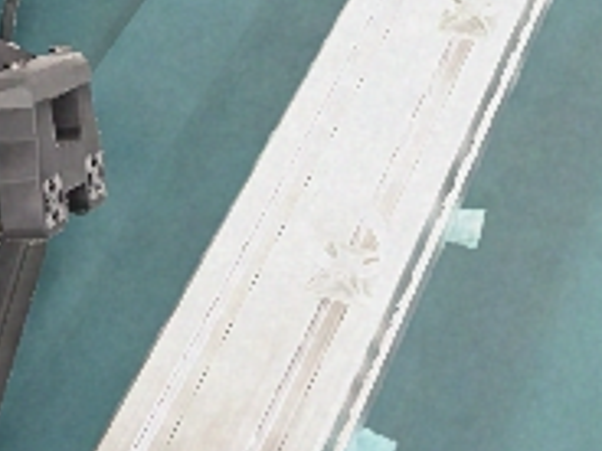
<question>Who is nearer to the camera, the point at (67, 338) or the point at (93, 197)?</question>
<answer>The point at (93, 197).</answer>
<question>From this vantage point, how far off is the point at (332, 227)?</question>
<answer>0.534 m.</answer>
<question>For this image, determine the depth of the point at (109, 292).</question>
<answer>0.563 m.</answer>
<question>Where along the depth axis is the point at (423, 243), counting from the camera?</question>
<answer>0.537 m.</answer>
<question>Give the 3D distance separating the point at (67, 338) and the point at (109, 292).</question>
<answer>0.021 m.</answer>
